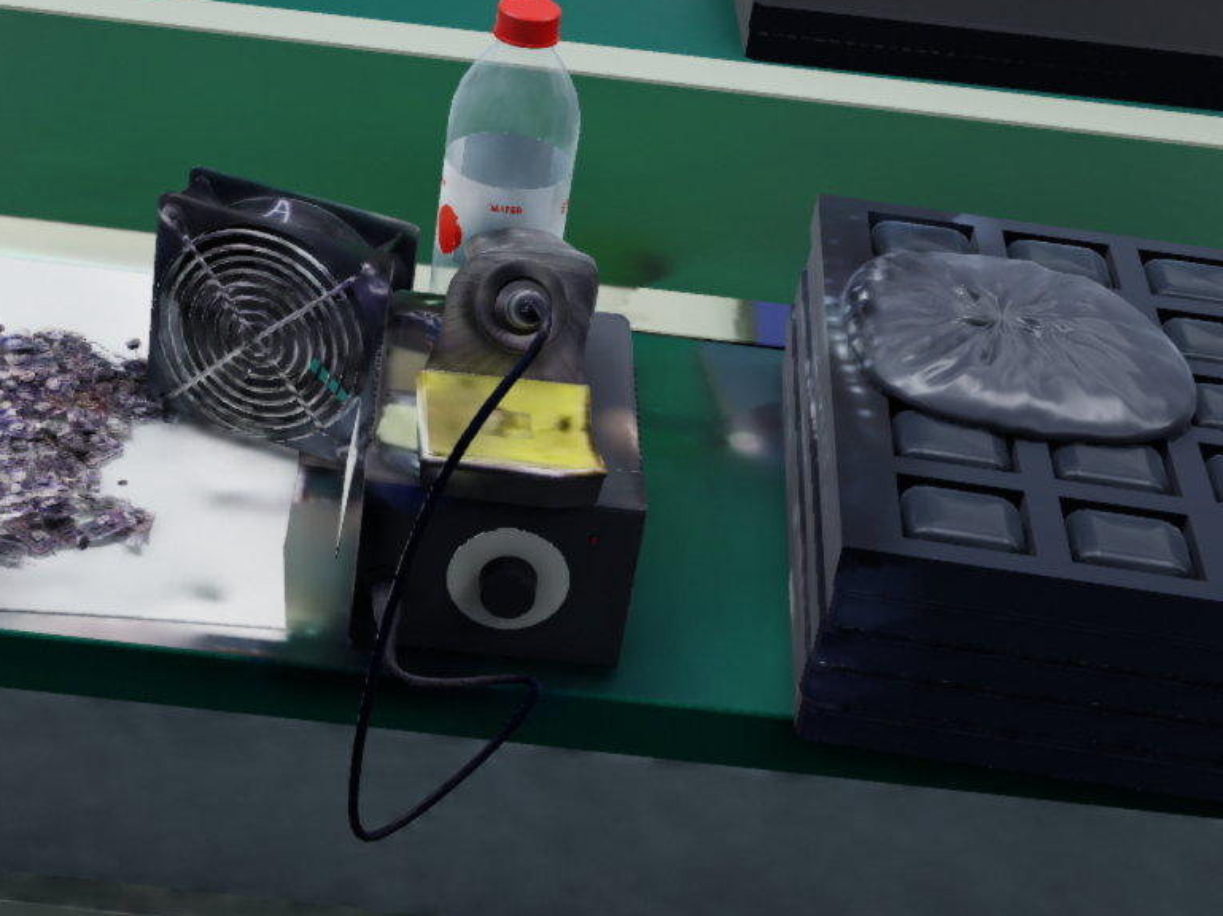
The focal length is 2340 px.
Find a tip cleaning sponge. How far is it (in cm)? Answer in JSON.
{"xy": [554, 428], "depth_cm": 101.6}
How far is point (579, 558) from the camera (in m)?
1.018
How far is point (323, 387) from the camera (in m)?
1.145
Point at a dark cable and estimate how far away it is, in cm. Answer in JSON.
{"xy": [380, 595], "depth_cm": 101.5}
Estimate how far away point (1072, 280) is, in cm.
115.4
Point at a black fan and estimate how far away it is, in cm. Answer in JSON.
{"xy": [279, 312], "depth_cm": 114.6}
